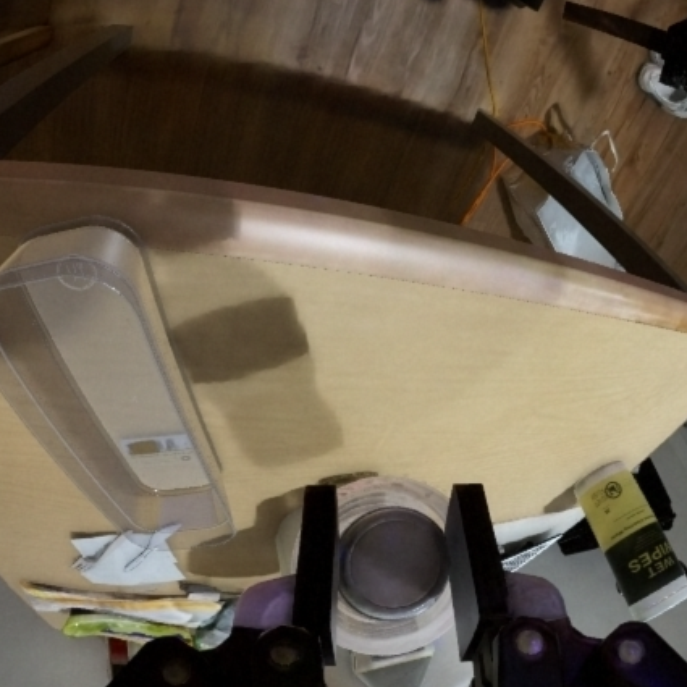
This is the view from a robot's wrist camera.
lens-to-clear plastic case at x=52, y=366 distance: 22 centimeters.
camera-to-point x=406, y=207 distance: 109 centimeters.
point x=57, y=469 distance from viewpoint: 31 centimeters.
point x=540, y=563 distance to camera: 117 centimeters.
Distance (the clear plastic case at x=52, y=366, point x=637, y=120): 138 centimeters.
